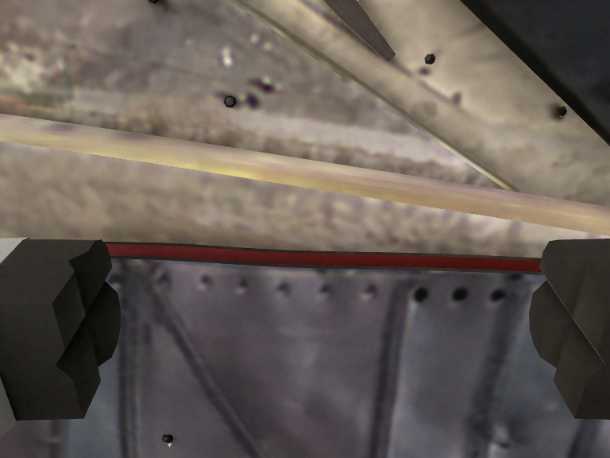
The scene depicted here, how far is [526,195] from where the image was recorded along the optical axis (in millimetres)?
158

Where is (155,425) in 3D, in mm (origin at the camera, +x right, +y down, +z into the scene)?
(-41, 54, 150)

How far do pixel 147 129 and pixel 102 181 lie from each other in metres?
0.025

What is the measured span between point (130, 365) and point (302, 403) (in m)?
0.046

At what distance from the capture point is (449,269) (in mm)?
123

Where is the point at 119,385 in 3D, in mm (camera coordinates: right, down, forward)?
(-49, 42, 145)

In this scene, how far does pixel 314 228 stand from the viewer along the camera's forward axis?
14.0 centimetres

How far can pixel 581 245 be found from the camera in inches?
2.76

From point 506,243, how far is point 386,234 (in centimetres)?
3.1

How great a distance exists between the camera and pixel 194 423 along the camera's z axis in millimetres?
149

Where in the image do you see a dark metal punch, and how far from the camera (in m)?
[345, 13], 0.147 m

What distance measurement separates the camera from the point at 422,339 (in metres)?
0.130

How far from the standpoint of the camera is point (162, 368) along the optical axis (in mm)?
142

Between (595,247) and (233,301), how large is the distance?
8.3 cm

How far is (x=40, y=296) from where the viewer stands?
6.0cm

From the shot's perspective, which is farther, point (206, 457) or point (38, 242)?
point (206, 457)
